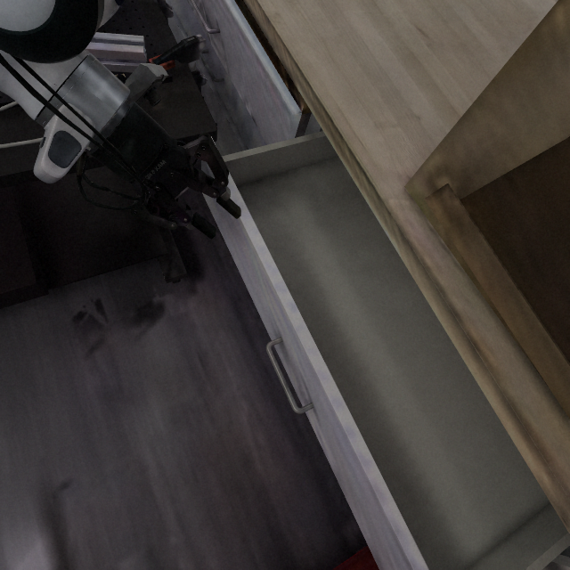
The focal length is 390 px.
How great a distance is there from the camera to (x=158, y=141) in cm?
41.9

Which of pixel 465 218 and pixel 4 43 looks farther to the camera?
pixel 465 218

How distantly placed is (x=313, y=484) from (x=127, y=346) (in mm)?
726

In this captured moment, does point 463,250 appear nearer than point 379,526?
No

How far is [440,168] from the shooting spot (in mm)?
526

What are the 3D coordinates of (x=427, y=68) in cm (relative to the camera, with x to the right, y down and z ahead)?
(26.1, -39.8, 71.5)

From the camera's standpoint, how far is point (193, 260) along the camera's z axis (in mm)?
1405

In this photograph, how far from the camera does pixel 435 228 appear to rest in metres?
0.57

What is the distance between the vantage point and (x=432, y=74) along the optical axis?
2.335 ft

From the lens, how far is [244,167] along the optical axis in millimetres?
675

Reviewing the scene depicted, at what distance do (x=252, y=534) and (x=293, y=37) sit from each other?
1.24m

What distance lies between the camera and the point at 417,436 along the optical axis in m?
0.60

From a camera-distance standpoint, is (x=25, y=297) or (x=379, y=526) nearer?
(x=379, y=526)

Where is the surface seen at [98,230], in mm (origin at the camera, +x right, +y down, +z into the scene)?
(-600, -176, 1253)

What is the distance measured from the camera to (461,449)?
1.999ft

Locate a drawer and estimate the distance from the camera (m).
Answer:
[245, 71], 0.789 m

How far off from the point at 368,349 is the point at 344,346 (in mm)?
41

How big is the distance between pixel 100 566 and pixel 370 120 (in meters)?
1.25
